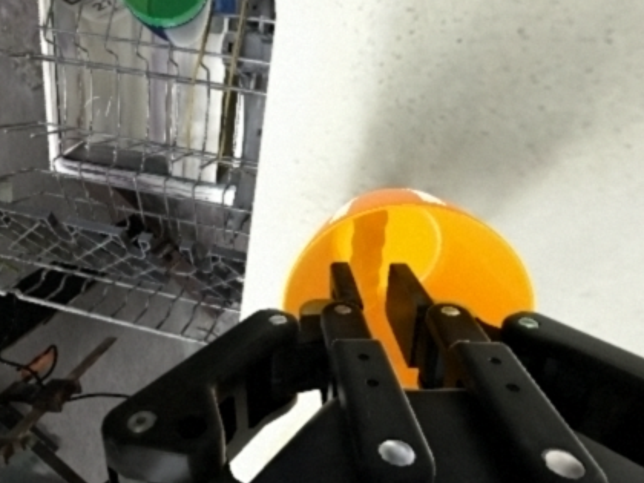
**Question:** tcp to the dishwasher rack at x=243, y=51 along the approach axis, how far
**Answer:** 349 mm

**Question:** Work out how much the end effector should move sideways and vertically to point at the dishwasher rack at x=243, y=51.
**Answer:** 78 mm left, 101 mm up

